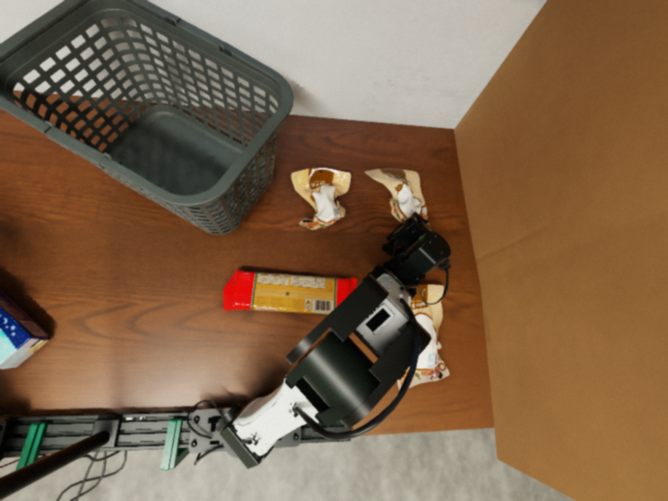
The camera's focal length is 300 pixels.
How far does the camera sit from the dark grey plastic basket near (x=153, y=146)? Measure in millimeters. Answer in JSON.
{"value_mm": 734}
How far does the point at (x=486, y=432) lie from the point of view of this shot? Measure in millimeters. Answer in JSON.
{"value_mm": 1353}
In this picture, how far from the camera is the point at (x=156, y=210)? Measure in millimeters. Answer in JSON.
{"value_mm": 711}
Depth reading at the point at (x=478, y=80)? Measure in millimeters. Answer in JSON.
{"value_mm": 757}
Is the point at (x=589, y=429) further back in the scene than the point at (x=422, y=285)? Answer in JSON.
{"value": false}
